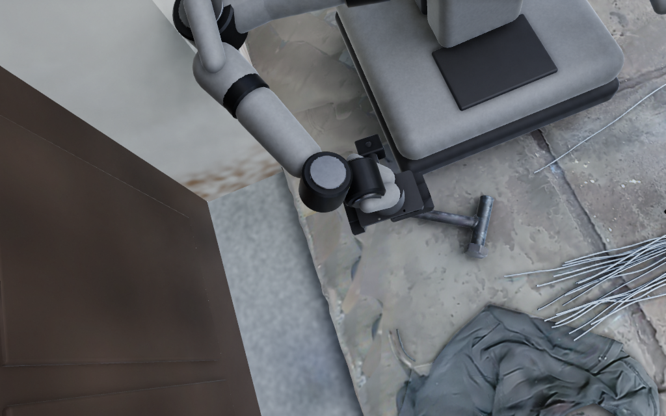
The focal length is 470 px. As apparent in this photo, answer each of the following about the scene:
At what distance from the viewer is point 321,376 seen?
1.079 m

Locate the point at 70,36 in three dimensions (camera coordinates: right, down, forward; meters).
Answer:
(-0.371, -0.243, 0.665)

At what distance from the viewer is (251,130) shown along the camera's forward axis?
0.614m

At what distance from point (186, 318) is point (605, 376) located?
2.676 feet

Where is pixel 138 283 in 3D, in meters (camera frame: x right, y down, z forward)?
(-0.321, 0.125, 0.776)

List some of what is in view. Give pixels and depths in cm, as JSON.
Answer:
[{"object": "dark steel bolt hammer", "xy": [471, 250], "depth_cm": 100.0}]

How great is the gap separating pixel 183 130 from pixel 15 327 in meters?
0.524

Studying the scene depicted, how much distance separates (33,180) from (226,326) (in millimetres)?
569

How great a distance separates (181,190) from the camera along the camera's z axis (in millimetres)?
1131

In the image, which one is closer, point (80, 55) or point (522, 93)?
point (80, 55)

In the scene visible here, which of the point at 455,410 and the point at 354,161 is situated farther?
the point at 455,410

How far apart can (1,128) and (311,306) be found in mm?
728

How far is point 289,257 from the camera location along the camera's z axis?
1.179 m

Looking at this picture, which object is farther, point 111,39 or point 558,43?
point 558,43

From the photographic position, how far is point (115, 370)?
0.660 metres

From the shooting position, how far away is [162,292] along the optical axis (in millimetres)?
842

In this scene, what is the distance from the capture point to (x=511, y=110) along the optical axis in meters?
0.927

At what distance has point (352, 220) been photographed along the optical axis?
0.755 m
